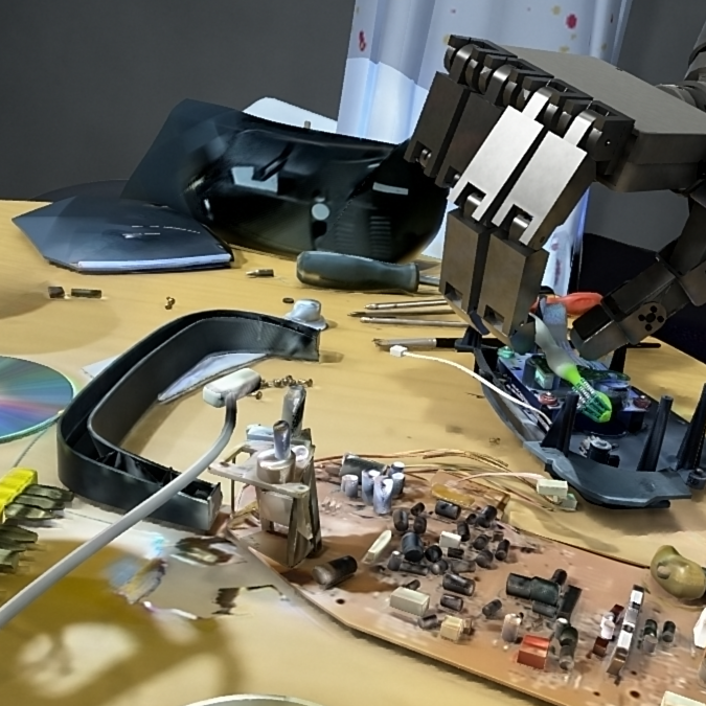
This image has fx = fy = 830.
Operator: What's the camera depth reading for the black carry handle at column 128, row 384? In centimetres, please.
Robot: approximately 45.0 cm
Operator: Estimate depth: the dark angular slab at column 115, row 222. In centimetres, please.
Robot: approximately 77.9 cm
Operator: Which has more distance from the camera: pixel column 485, row 316 or the brown circuit board at column 325, row 526?
Robot: pixel column 485, row 316
Operator: Range to pixel column 265, row 652? In centimetres, please.
Robot: approximately 29.9 cm
